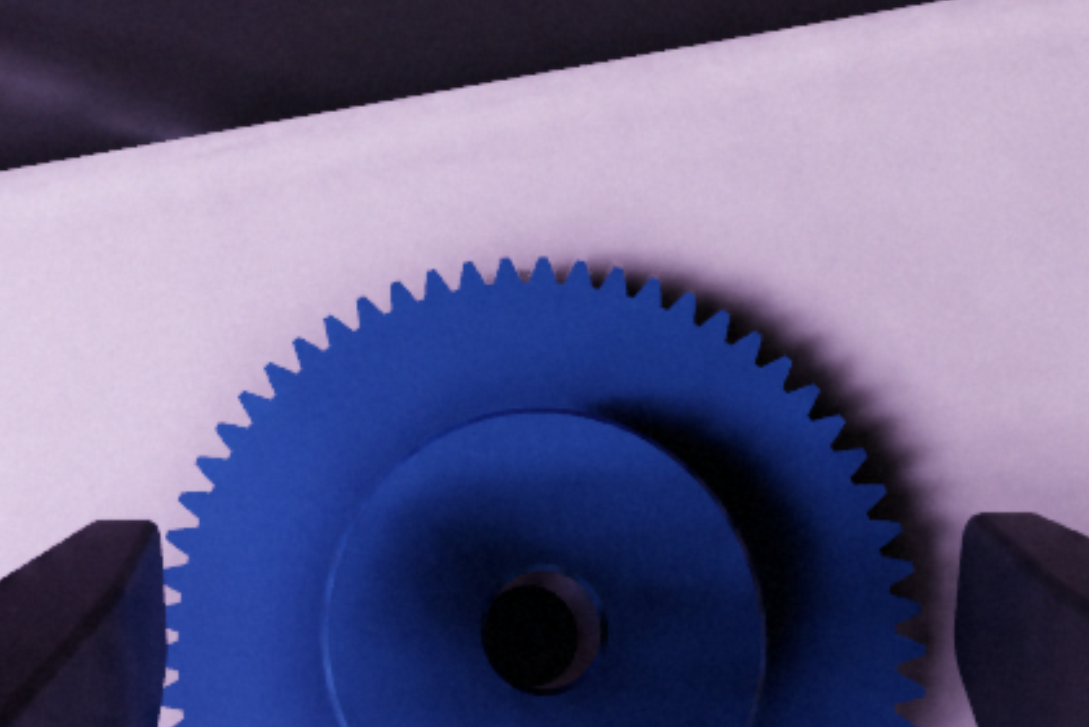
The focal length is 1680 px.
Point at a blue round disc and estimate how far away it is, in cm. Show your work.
Position in the image: (738, 487)
Opposite edges: (199, 521), (889, 521)
Apparent size = 889 − 199 = 690 px
Physical size ≈ 5.7 cm
Distance = focal length × physical size ÷ apparent size = 1680 × 5.7 ÷ 690 = 13.9 cm
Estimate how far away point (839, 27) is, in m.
0.161
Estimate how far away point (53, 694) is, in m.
0.081
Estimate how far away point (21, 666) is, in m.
0.080
